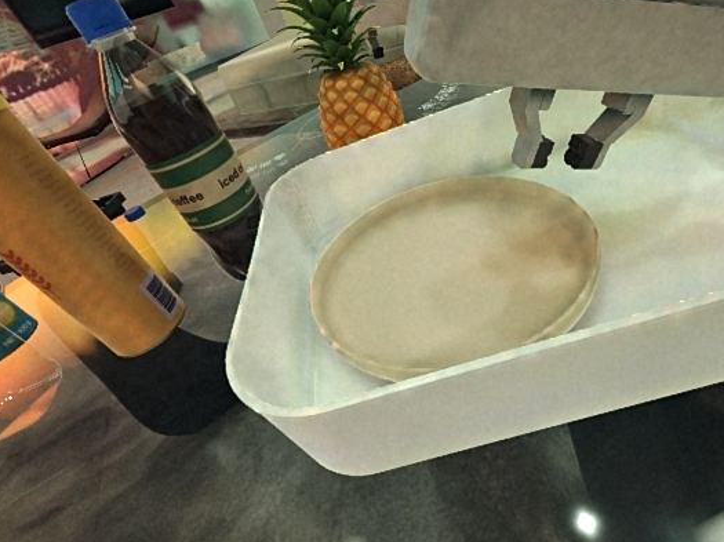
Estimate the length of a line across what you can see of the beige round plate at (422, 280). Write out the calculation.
Actual span ≈ 19.6 cm
Opposite edges: (310, 312), (596, 230)
Apparent span = sqrt((596 - 310)^2 + (312 - 230)^2) = 298 px
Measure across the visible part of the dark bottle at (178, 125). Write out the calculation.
Actual span ≈ 6.1 cm
Opposite edges: (138, 157), (206, 105)
Apparent span = sqrt((206 - 138)^2 + (157 - 105)^2) = 86 px
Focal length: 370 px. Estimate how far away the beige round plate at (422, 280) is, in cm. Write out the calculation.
Depth = focal length * actual span / apparent span = 370 * 19.6 / 298 = 24.3 cm
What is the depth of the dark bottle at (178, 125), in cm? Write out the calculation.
Depth = focal length * actual span / apparent span = 370 * 6.1 / 86 = 26.2 cm
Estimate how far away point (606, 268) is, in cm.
23.0
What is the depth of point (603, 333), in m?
0.12
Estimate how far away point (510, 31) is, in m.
0.17
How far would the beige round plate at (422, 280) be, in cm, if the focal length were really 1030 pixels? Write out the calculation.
Depth = focal length * actual span / apparent span = 1030 * 19.6 / 298 = 67.7 cm
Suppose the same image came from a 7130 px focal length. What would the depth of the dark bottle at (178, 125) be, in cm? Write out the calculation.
Depth = focal length * actual span / apparent span = 7130 * 6.1 / 86 = 505.7 cm
